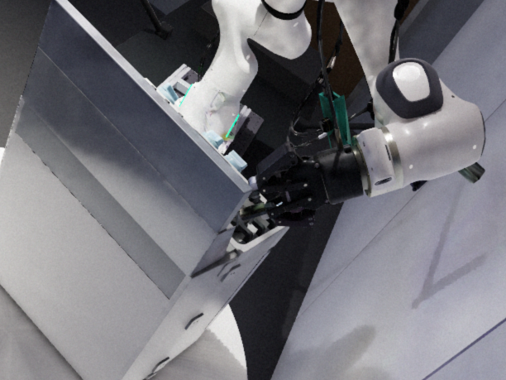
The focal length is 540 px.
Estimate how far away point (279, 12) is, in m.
1.190
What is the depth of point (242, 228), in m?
0.818
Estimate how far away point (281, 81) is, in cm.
200.3
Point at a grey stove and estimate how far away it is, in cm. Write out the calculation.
Pixel: (126, 292)
Opposite edges: (14, 116), (213, 322)
Size in the image = √((213 - 14)² + (322 - 116)²) = 286 px
Real size ≈ 46.0 cm
Distance from the camera = focal length · real size / size in the image = 540 · 46.0 / 286 = 86.9 cm
